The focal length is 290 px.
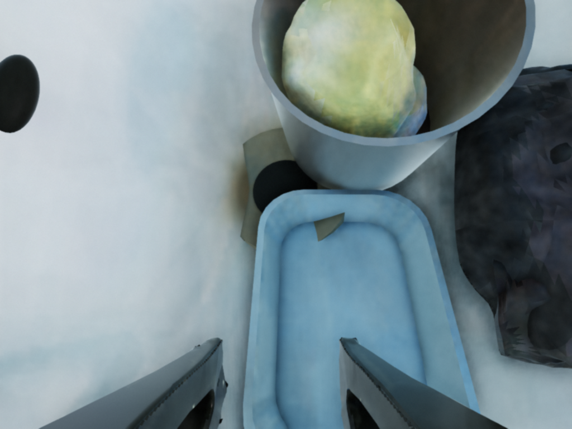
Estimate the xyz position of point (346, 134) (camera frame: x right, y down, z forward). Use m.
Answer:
(0.018, -0.024, 0.086)

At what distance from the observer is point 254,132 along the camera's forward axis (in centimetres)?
17.3

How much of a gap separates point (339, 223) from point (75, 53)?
0.431ft

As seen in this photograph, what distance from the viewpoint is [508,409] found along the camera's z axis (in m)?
0.11

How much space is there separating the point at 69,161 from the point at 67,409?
77 mm

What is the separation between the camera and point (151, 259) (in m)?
0.12

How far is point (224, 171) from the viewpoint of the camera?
16.0 centimetres

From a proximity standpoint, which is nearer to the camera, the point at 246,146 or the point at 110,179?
the point at 110,179

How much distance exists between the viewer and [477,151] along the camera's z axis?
0.11 m

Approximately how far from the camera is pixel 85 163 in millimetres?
107

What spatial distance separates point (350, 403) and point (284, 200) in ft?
0.30

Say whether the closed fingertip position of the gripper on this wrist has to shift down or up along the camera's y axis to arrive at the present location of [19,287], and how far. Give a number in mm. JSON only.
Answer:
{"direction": "up", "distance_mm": 22}

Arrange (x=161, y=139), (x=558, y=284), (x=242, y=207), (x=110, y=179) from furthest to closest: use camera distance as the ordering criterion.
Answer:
(x=242, y=207), (x=161, y=139), (x=110, y=179), (x=558, y=284)

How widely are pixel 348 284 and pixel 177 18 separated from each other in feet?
0.50

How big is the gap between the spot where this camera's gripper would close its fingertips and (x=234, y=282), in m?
0.06

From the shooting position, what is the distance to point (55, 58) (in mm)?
102

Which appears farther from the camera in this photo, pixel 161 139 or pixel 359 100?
pixel 161 139

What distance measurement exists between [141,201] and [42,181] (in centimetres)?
3.4

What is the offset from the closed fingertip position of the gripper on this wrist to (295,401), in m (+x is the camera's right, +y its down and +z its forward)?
(0.005, 0.030, 0.026)

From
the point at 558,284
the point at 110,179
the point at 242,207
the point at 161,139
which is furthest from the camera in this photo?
the point at 242,207

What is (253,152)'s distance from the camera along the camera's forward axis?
0.17 metres

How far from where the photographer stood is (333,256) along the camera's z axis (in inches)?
5.69

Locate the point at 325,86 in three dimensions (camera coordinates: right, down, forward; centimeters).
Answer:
(1.2, -4.0, 9.1)

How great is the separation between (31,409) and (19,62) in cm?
10.0

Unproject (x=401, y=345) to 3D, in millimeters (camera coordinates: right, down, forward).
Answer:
(49, 55, 123)

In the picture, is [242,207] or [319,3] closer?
[319,3]

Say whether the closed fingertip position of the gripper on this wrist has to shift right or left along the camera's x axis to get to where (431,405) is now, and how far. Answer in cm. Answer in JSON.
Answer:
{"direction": "right", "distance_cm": 2.4}
